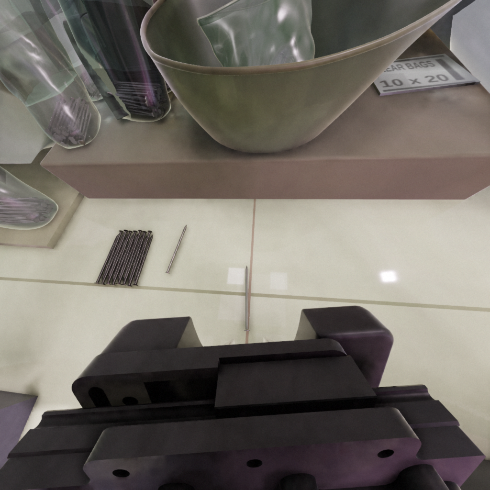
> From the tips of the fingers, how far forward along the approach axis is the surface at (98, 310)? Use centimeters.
Approximately 6.5 cm.
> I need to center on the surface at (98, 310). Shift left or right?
Left, judging by the image.
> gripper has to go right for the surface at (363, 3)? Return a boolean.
true
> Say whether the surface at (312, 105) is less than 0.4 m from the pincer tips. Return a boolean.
true
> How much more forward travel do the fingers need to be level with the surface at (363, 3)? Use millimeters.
The surface at (363, 3): 153 mm.
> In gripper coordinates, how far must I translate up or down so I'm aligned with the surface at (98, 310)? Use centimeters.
Shift 1.8 cm down.
